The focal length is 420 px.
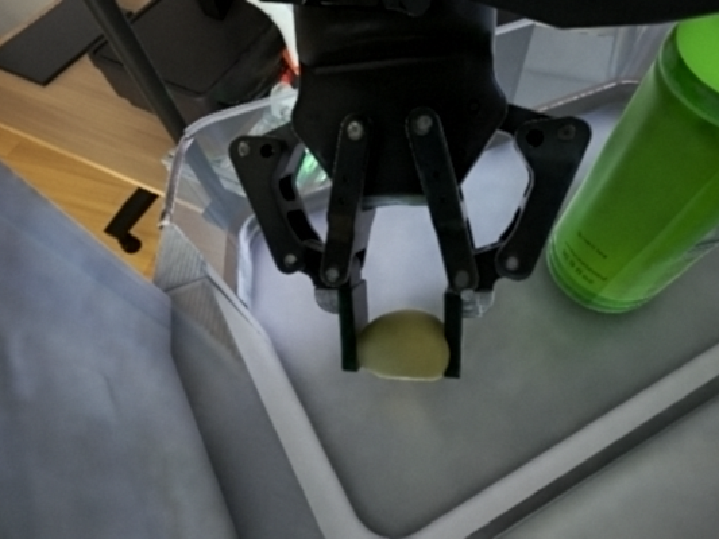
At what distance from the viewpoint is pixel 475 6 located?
0.131 m

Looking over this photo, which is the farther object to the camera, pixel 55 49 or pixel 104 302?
pixel 55 49

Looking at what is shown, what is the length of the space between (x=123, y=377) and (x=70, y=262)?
0.110 ft

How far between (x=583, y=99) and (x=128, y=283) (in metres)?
0.316

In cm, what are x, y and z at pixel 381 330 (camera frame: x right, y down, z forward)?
(0.9, 2.5, 17.2)

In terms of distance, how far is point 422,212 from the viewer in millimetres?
290

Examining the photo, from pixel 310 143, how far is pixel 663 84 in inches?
5.00

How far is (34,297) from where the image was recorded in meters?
0.097

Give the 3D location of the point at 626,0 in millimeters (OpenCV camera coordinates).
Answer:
(39, -40, 60)

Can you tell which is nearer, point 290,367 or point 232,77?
point 290,367

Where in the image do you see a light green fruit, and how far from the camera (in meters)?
(390, 334), 0.168 meters

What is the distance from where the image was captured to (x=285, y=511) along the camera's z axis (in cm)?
13.0

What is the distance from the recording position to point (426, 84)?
0.149m

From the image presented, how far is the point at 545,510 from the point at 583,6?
0.126 m

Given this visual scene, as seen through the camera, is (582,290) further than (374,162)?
Yes

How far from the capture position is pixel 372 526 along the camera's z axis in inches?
8.15

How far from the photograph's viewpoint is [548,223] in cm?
14.5

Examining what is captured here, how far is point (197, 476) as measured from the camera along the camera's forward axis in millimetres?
125
